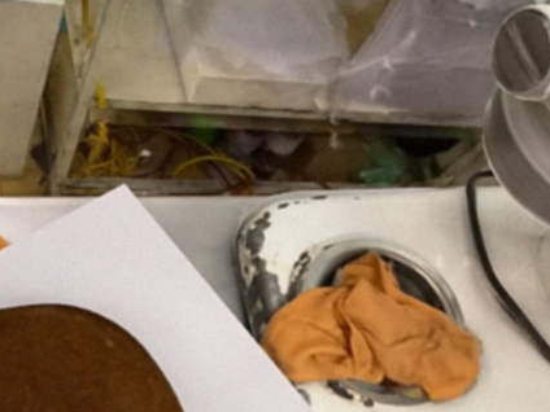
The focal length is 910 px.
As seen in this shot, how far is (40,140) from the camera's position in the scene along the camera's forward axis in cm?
165.2

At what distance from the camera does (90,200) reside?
2.319 feet

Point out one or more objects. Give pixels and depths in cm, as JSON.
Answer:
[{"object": "orange cloth", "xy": [358, 309], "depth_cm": 67.7}]

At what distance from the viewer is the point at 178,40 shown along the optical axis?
1.450 m

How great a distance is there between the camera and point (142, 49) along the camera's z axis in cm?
144.7

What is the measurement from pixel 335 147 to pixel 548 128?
52.18 inches

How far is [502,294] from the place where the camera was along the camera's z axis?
0.698 metres

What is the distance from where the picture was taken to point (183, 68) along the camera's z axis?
1432 millimetres

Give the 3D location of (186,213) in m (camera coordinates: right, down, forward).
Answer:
(-0.072, 0.006, 0.734)

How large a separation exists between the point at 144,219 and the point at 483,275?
29.9 cm

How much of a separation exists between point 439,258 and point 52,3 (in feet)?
2.440

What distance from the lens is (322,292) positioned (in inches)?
26.75

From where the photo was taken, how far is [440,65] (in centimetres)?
144.7

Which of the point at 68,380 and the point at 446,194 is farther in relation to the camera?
the point at 446,194

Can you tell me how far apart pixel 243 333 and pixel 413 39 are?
0.935 m

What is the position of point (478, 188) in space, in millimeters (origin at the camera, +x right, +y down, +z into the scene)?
(178, -15, 818)
